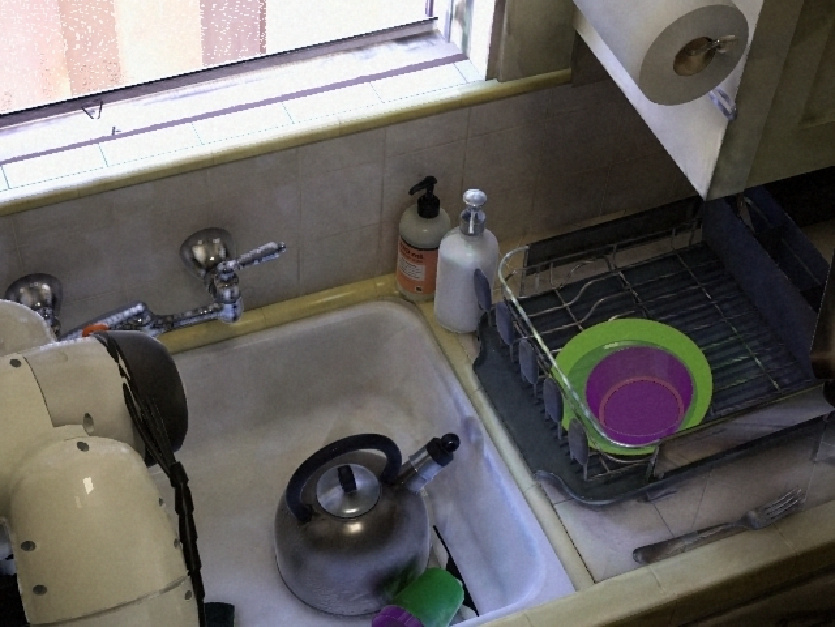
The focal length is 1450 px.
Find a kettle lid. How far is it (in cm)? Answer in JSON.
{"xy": [347, 487], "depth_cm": 167.0}
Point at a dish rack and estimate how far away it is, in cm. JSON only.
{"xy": [774, 404], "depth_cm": 161.2}
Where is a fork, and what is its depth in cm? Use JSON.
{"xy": [762, 520], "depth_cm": 164.9}
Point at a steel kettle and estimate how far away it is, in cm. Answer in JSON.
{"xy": [389, 549], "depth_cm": 168.1}
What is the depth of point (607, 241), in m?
1.816
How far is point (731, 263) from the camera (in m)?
1.819
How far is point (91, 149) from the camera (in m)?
1.609
